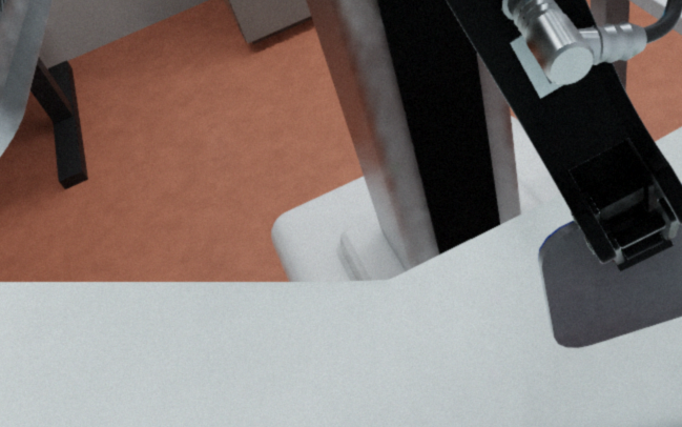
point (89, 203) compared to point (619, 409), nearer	point (619, 409)
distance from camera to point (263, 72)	2.112 meters
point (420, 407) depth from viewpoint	0.429 meters
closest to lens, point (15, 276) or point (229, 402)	point (229, 402)
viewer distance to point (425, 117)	0.773 meters
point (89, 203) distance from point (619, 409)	1.723 meters
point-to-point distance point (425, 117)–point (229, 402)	0.417 meters
